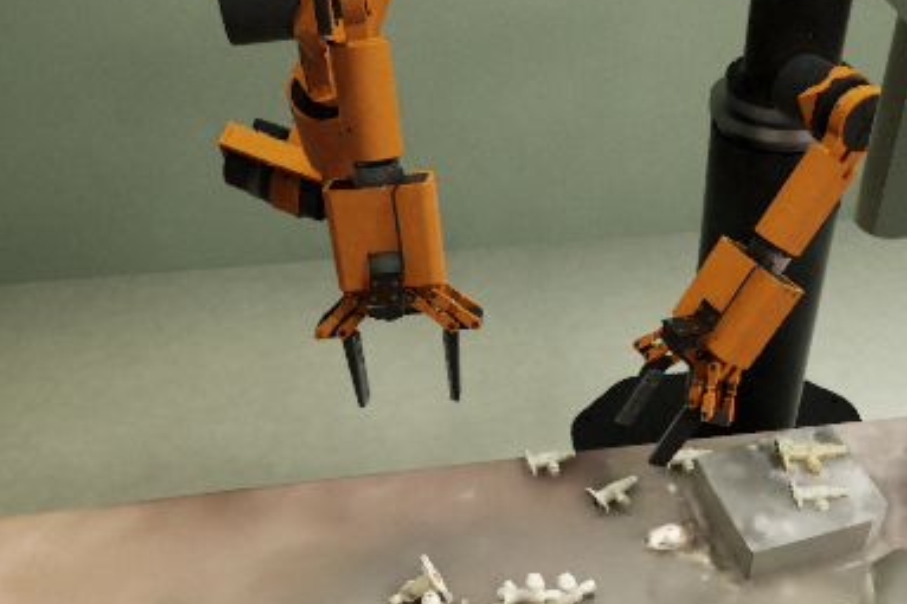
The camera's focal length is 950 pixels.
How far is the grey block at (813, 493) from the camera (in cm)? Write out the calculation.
Real size ≈ 14.7 cm
Opposite edges: (712, 521), (869, 478)
Size in the image = √((869 − 712)² + (521 − 478)²) = 163 px
Distance = focal length × real size / size in the image = 950 × 14.7 / 163 = 85.7 cm
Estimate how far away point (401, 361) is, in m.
2.363
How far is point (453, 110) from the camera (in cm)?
241.5
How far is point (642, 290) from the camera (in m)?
2.505
